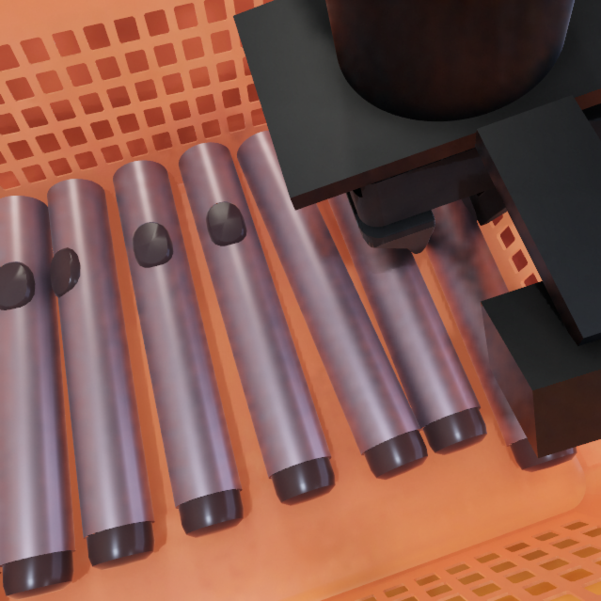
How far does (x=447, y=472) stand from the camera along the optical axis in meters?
0.219

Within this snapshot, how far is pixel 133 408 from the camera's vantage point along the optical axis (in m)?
0.210

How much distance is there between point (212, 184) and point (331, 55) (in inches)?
3.62

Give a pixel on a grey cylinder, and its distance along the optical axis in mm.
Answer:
(270, 376), 207 mm

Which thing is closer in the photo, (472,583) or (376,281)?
(472,583)

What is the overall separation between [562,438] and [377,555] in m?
0.114

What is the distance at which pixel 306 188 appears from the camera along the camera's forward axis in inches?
5.68

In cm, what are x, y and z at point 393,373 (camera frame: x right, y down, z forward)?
(3.3, 2.6, 21.2)

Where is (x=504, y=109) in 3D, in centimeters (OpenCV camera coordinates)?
(4.8, -4.5, 14.1)

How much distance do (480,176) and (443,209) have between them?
0.240 feet

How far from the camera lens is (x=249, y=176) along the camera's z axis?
0.247m

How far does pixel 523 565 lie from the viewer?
173 millimetres

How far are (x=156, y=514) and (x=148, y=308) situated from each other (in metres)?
0.073

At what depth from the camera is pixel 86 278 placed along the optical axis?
22.1 centimetres

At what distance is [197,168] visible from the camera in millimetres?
241

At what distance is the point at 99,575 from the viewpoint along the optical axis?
205 mm

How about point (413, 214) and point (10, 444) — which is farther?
point (10, 444)

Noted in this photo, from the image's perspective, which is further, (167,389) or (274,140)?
(167,389)
